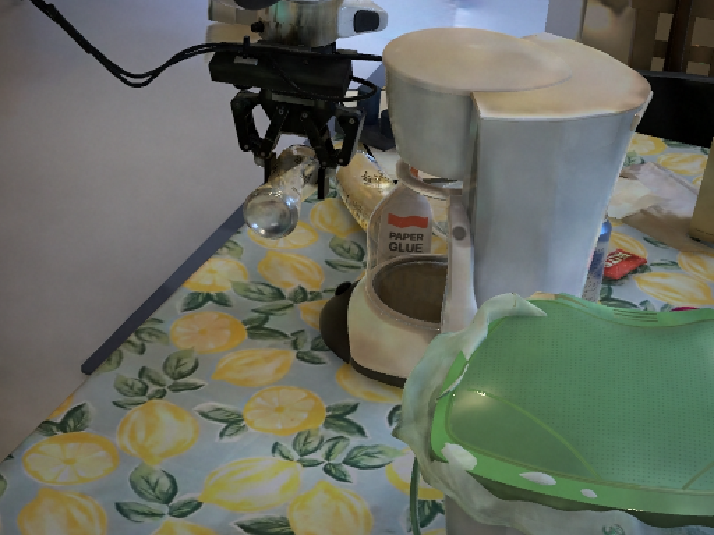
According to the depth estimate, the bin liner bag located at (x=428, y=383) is 37in from the camera.
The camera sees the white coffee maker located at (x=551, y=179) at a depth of 45in.
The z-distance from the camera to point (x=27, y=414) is 96in.
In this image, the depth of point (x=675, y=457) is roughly 34in.
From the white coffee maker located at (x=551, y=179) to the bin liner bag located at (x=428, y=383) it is 11in.
